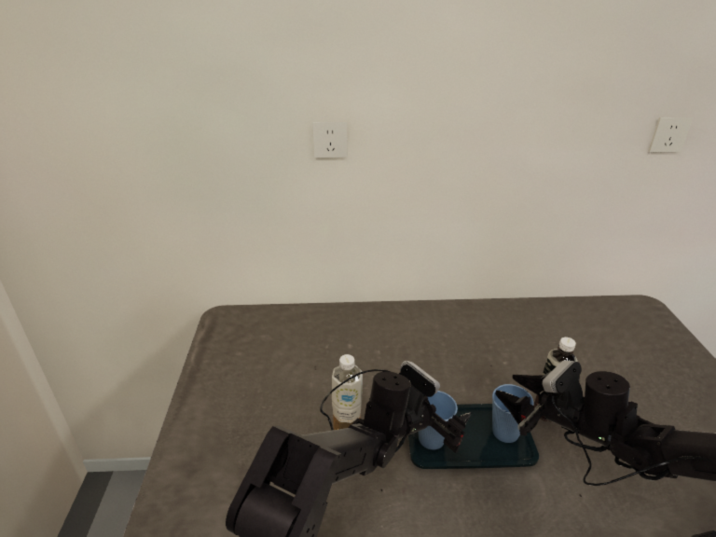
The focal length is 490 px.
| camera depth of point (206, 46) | 1.09 meters |
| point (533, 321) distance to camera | 1.40 meters |
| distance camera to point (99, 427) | 1.72 meters |
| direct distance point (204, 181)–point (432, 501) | 0.92 meters |
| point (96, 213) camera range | 1.29 meters |
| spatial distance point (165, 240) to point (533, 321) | 1.06 meters |
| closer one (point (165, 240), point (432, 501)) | point (432, 501) |
